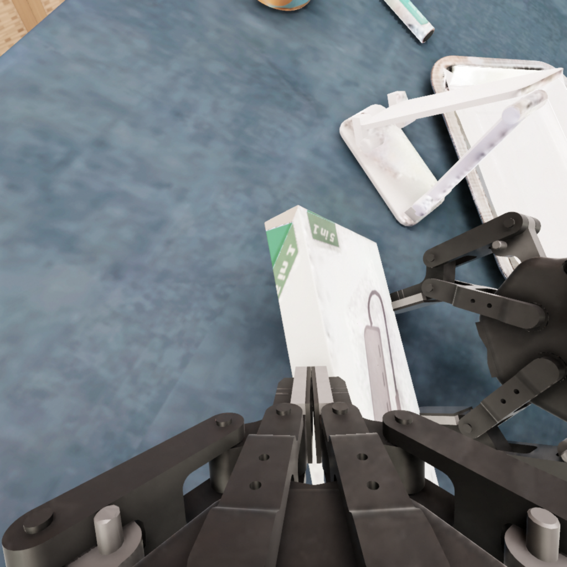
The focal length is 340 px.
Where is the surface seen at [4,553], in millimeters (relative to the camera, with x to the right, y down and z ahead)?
(-53, 51, 65)

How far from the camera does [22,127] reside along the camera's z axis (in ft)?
0.784

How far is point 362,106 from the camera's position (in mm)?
318

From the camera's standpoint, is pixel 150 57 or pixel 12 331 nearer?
pixel 12 331

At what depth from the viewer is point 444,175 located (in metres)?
0.265

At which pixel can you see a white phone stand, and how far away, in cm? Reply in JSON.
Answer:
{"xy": [395, 163], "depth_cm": 30.1}

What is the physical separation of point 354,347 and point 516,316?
3.25 inches

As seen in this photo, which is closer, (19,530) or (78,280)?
(19,530)

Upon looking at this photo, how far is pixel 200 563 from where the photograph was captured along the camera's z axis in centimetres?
5.1

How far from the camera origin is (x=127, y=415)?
20.5 cm

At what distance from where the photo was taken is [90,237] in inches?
9.01

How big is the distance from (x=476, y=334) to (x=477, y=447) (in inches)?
8.60

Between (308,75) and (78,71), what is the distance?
0.189 m

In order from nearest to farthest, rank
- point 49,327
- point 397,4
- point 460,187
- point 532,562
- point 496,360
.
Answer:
point 532,562, point 496,360, point 49,327, point 460,187, point 397,4

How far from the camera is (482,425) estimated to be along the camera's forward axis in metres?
0.192

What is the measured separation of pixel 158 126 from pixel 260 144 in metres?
0.080

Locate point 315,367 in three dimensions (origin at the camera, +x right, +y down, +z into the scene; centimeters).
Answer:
(1.4, 3.6, 14.7)

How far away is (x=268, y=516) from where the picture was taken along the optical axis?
5.9 centimetres
